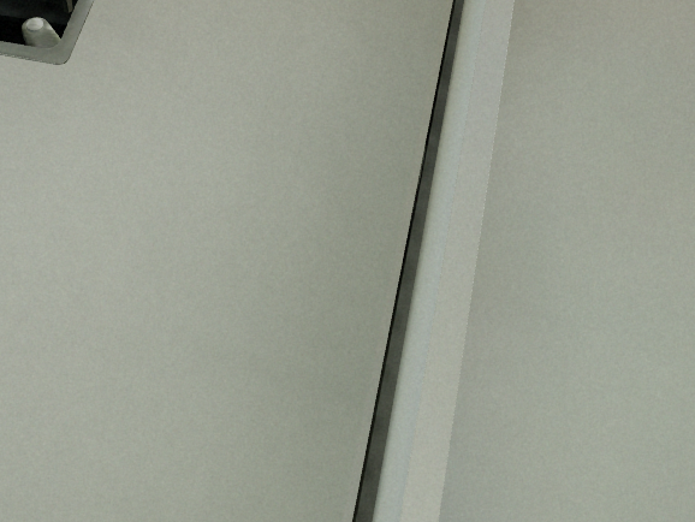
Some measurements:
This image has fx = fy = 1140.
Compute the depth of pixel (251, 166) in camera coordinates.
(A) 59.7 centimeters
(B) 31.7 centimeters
A
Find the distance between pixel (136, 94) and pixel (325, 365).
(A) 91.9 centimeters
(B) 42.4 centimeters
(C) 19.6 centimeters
C
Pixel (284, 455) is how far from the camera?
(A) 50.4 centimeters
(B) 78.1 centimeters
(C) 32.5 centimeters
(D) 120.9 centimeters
A
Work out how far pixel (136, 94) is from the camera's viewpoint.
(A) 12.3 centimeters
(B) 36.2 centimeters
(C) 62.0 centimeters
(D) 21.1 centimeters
C
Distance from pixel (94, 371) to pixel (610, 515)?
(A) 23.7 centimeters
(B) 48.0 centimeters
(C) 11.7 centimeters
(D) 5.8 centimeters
A
